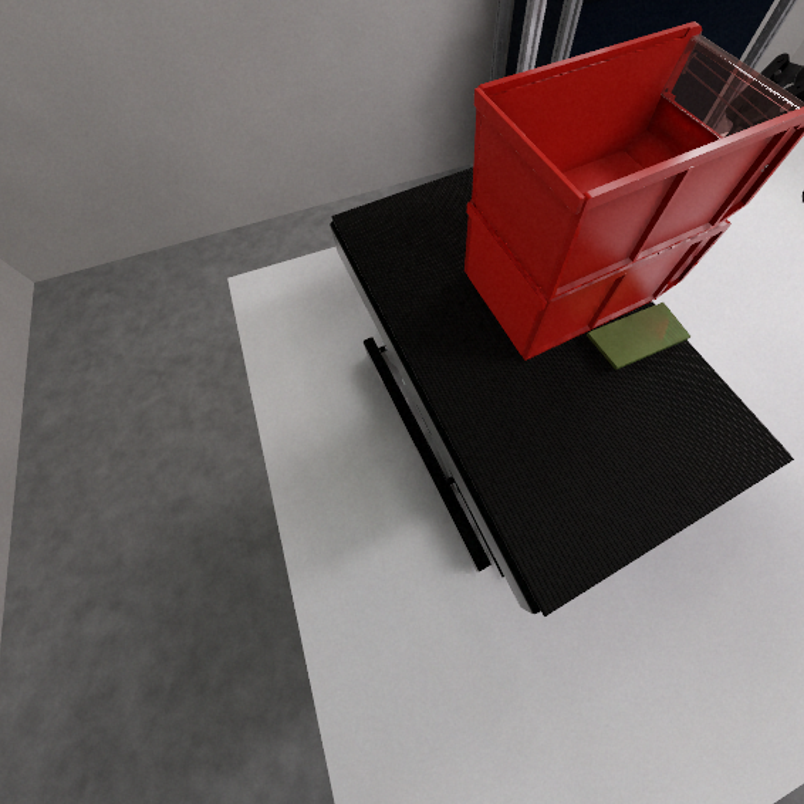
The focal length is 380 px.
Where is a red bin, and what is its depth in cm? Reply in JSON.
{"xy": [605, 192], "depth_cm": 17.5}
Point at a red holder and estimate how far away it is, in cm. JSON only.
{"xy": [513, 311], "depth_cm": 29.4}
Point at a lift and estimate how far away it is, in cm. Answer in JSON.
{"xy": [614, 448], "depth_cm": 28.5}
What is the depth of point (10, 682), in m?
1.038
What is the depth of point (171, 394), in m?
1.424
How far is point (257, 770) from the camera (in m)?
0.954
